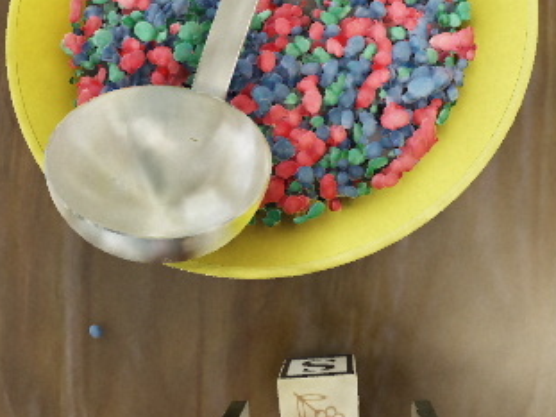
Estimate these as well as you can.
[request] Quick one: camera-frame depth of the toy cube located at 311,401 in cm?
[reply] Roughly 18.8 cm.
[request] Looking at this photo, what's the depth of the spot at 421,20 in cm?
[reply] Roughly 17.7 cm.
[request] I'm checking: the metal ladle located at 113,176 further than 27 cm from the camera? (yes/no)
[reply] No.
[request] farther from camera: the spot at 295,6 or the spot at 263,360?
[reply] The spot at 263,360.
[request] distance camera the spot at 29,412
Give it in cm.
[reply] Roughly 23.6 cm.
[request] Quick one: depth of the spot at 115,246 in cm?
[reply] Roughly 12.9 cm.
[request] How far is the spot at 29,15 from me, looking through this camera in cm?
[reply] Roughly 17.0 cm.
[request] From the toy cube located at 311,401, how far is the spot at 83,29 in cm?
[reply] Roughly 16.2 cm.
